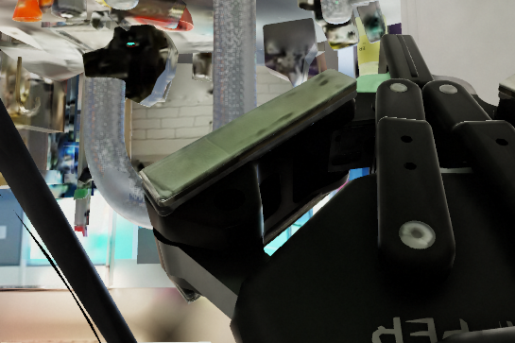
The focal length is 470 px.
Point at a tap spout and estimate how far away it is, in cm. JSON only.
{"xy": [228, 53], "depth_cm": 20.6}
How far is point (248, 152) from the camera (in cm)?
9.7
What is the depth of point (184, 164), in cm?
9.1
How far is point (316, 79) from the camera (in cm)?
12.0
